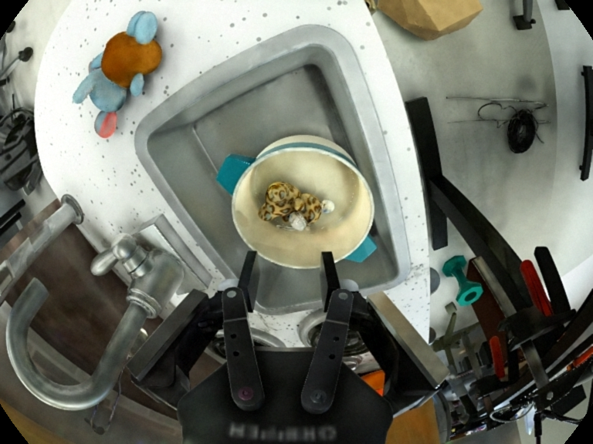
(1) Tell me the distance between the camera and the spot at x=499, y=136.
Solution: 62 cm
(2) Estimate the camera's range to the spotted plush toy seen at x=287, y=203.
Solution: 23 cm
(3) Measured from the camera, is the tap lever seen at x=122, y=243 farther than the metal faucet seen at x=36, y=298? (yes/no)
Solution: yes
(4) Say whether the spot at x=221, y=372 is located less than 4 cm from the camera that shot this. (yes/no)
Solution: no
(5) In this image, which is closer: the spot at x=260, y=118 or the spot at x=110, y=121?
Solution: the spot at x=110, y=121
